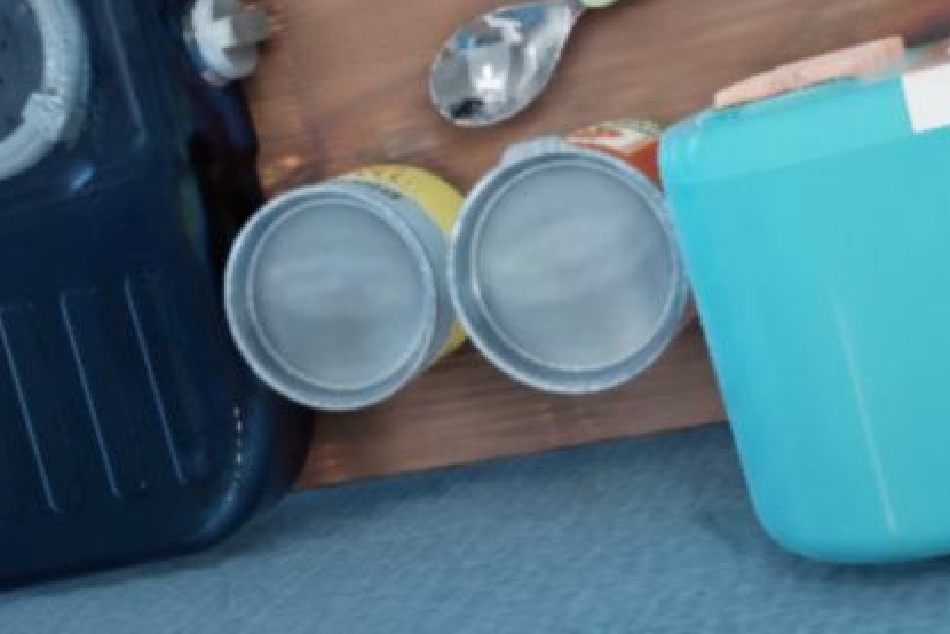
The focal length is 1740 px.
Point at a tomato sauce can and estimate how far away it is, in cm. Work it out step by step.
Pixel: (527, 294)
Opposite edges: (548, 135), (587, 393)
Size in the image = sqrt((587 - 548)^2 + (393 - 135)^2) = 261 px
Real size ≈ 6.9 cm
Depth = focal length * real size / size in the image = 1740 * 6.9 / 261 = 46.0 cm
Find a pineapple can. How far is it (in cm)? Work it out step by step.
Pixel: (319, 305)
Opposite edges: (342, 176), (349, 409)
Size in the image = sqrt((349 - 342)^2 + (409 - 176)^2) = 233 px
Real size ≈ 6.8 cm
Depth = focal length * real size / size in the image = 1740 * 6.8 / 233 = 50.8 cm
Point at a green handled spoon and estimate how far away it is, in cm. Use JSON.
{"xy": [484, 78], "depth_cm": 53.7}
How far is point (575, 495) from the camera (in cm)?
53.4
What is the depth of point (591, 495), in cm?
52.9
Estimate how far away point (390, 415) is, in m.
0.566
